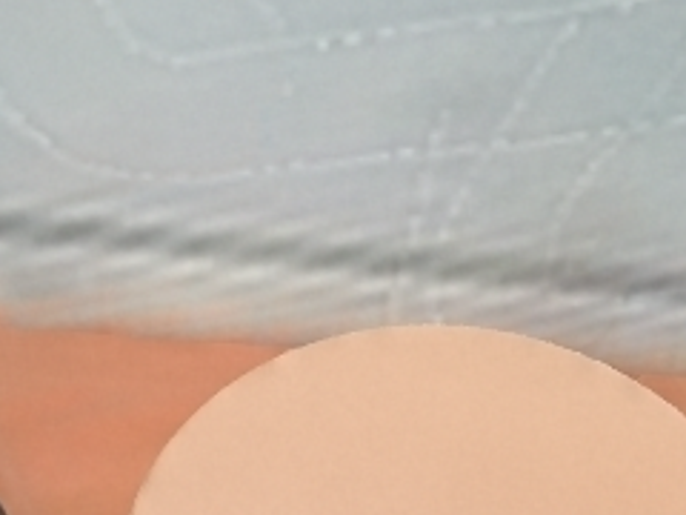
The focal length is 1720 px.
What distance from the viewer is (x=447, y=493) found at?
0.11 m

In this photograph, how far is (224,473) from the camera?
106mm

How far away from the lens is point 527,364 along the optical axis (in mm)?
114

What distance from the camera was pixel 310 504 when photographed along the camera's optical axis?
0.10 metres

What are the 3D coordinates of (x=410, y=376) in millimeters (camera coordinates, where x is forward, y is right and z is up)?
(113, 4, -8)

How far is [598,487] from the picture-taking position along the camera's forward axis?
0.352 ft

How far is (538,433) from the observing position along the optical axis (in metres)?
0.11

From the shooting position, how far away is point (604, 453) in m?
0.11

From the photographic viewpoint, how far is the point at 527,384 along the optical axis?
11.3 centimetres

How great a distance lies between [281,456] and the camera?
108mm
